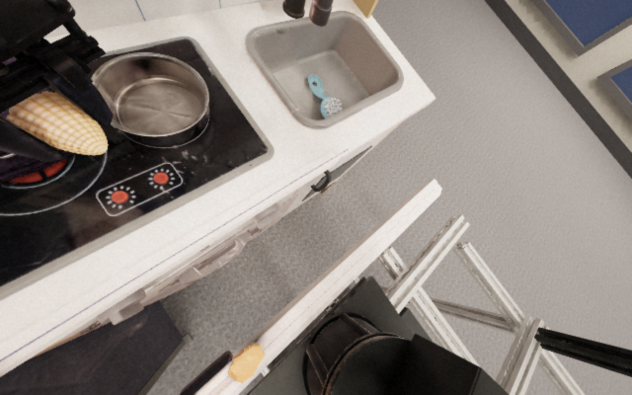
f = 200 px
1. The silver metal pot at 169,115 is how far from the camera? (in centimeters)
22.6 cm
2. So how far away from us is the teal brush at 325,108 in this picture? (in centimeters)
36.0 cm
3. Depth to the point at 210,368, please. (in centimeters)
17.7 cm
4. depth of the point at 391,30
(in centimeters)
149.2 cm
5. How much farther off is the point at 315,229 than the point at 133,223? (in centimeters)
71.9 cm
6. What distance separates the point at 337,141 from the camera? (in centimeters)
28.9 cm
